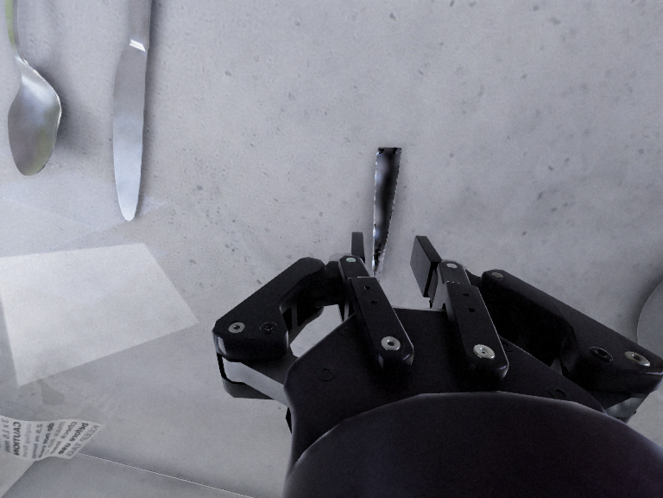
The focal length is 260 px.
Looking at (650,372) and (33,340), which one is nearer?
(650,372)

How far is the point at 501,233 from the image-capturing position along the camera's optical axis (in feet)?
0.635

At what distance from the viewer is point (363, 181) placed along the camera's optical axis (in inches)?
7.25

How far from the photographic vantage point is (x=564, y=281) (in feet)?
0.680

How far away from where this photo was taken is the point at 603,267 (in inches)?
7.88

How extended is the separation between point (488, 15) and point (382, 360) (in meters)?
0.187

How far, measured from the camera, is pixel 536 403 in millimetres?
38

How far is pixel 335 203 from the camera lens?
0.192m

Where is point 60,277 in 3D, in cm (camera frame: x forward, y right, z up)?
(23.7, -24.5, -2.5)

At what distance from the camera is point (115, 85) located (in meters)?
0.165

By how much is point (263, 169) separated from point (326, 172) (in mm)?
45

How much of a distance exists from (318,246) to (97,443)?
42.9 cm

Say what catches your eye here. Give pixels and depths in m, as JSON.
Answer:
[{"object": "table knife", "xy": [135, 96], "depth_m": 0.166}, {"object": "silver spoon", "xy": [39, 107], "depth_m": 0.175}]

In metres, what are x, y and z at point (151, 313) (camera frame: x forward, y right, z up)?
(0.249, -0.171, -0.061)

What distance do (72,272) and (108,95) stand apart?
16.2cm

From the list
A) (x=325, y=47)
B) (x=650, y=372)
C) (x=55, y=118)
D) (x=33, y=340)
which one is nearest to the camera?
(x=650, y=372)

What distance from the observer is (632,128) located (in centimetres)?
16.0

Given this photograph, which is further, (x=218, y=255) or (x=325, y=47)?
(x=218, y=255)
